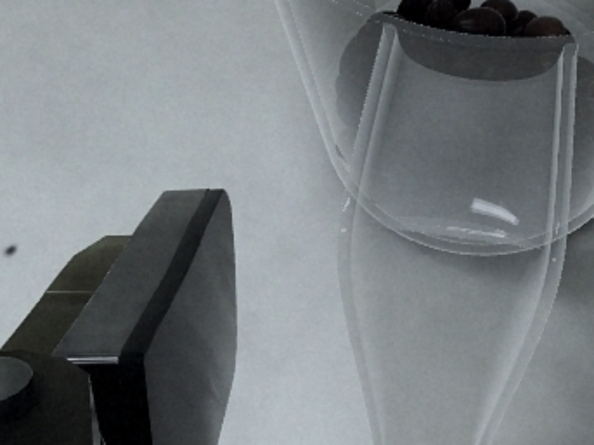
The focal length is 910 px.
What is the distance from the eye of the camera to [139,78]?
220mm

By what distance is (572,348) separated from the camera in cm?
18.2

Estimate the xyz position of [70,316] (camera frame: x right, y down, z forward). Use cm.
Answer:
(-1.8, 0.8, 7.6)

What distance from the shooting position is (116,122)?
0.705 ft

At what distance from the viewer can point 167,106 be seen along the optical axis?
0.22 m

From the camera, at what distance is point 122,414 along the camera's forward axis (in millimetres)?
64

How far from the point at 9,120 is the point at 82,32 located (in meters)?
0.03

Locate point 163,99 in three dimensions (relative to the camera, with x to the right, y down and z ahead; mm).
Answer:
(-31, -29, 217)

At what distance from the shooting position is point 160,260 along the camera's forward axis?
77mm

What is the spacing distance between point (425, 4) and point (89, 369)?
0.513 ft

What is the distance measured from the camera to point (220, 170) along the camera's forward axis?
20.7 cm

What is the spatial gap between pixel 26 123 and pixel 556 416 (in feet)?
0.45

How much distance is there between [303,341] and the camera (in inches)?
7.40

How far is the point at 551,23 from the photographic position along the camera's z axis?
196mm

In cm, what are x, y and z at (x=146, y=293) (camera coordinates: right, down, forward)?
(-1.2, 0.5, 7.1)
